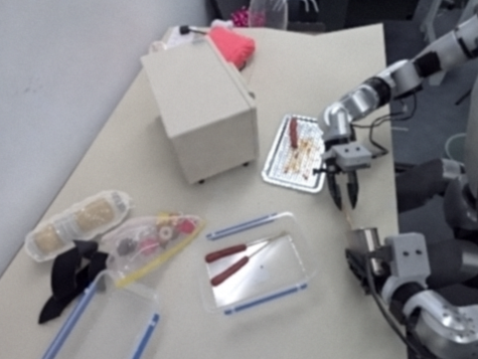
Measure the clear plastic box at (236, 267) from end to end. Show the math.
Actual size ~ 20.2 cm
Edges: (197, 281), (308, 244)
Size in pixels = sqrt((308 - 197)**2 + (281 - 244)**2) = 117 px
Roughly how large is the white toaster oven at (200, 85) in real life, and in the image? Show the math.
Actual size ~ 32.7 cm
Edges: (185, 42), (230, 167)
Size in pixels = sqrt((230 - 185)**2 + (167 - 42)**2) = 133 px
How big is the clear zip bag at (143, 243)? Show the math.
Actual size ~ 18.4 cm
Edges: (106, 261), (198, 217)
Size in pixels = sqrt((198 - 106)**2 + (261 - 217)**2) = 102 px
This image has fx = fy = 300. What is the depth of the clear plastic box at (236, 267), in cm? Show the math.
Distance from the camera = focal length * actual size / size in pixels = 300 * 20.2 / 117 = 51.8 cm
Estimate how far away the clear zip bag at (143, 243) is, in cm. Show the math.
Distance from the camera = focal length * actual size / size in pixels = 300 * 18.4 / 102 = 54.1 cm
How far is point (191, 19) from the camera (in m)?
1.345
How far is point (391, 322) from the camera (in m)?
0.377
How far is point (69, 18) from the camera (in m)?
0.712
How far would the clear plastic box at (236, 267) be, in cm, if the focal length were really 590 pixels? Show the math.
Distance from the camera = focal length * actual size / size in pixels = 590 * 20.2 / 117 = 101.9 cm
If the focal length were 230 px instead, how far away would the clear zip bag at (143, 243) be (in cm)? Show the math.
Distance from the camera = focal length * actual size / size in pixels = 230 * 18.4 / 102 = 41.5 cm
